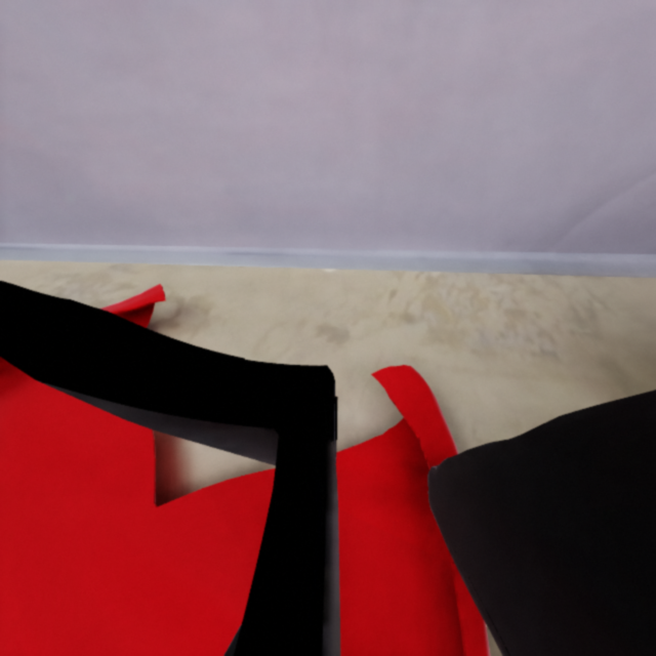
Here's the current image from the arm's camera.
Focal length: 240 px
Operator: which direction should the robot hand go, and how much, to face point (622, 253) straight on
Give it in mm. Don't use digits.
Robot: Two hundred eighty-five millimetres to the right, ninety-one millimetres up
Operator: How far sideways must you move the gripper to be aligned with point (444, 36) (mm)? Don't use digits.
Robot: Fifty-one millimetres to the right
Operator: What left-right shift would put the TCP in line with point (511, 405) (mm)? Don't use digits.
Robot: Eighty-eight millimetres to the right
